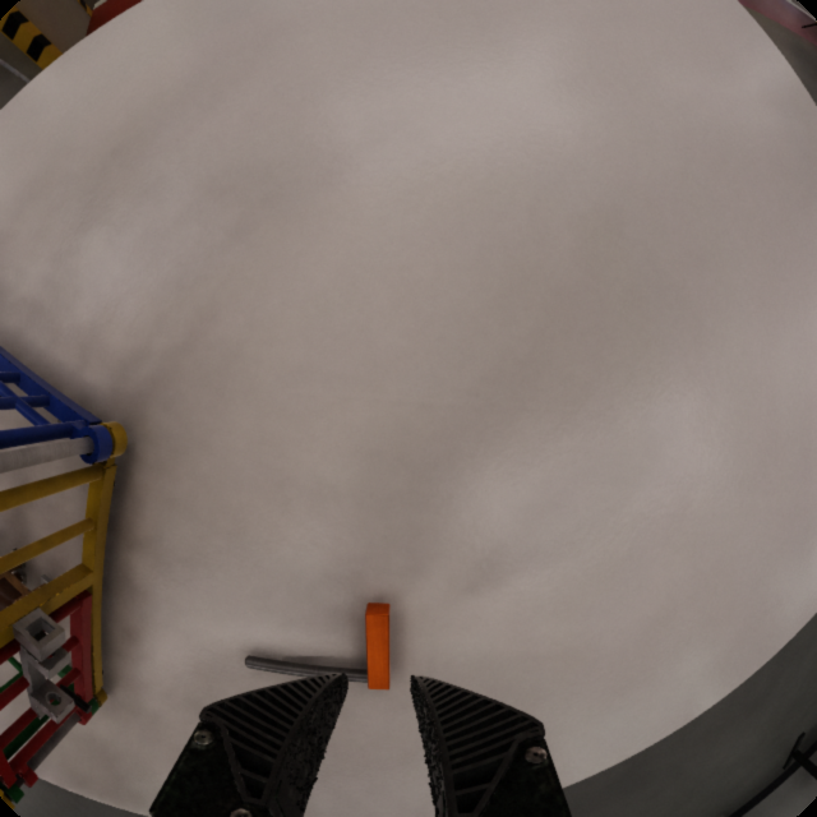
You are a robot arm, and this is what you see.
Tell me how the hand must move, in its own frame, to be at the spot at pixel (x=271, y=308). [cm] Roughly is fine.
Move the gripper 4cm left, 12cm up and 3cm forward.
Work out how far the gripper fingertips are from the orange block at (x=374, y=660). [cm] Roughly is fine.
2cm from the fingertips.
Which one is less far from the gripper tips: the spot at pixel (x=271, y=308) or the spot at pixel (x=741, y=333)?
The spot at pixel (x=271, y=308) is closer.
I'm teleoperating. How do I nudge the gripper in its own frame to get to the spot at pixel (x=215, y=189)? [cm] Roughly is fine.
Roughly 7cm left, 18cm up and 3cm forward.
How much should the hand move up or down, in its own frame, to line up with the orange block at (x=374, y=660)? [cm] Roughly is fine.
It's 1cm down in the gripper's frame.
